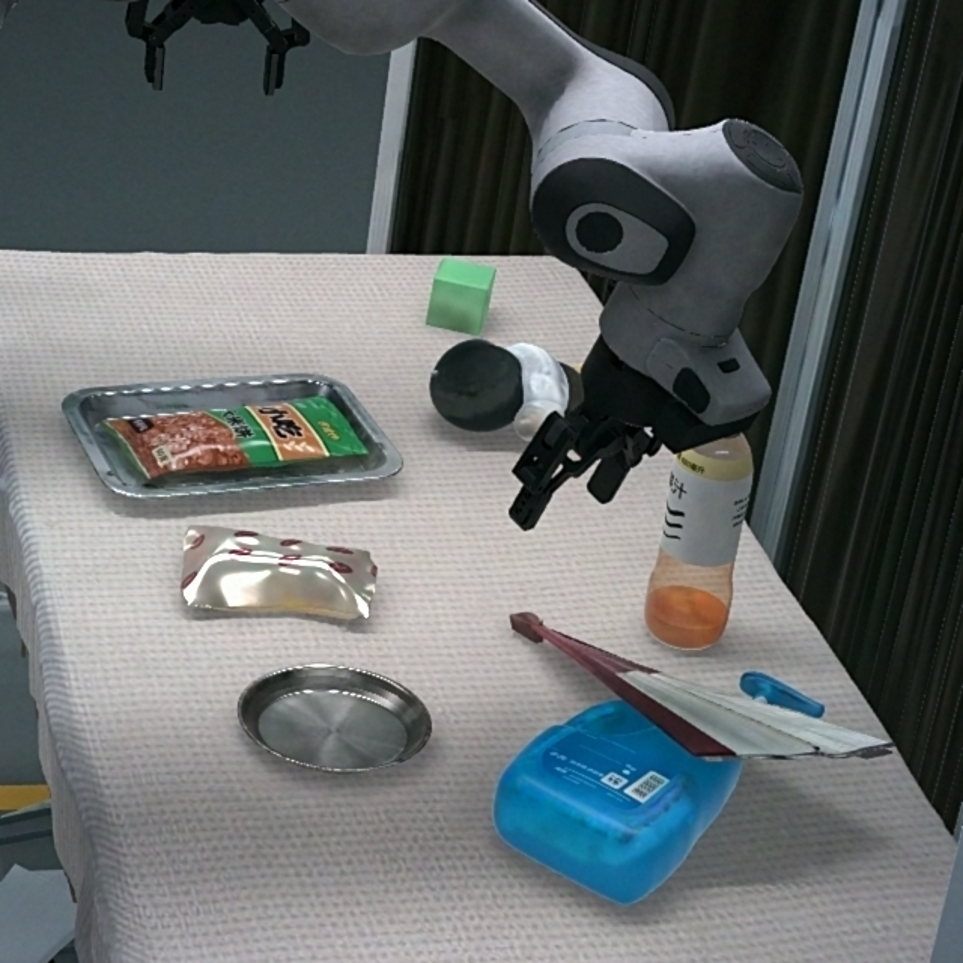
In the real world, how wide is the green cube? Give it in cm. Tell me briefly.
Roughly 6 cm.
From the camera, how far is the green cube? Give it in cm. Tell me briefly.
Maybe 280 cm.
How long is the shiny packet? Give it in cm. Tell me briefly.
Looks like 15 cm.
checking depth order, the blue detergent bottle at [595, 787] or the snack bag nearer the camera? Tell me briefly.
the blue detergent bottle
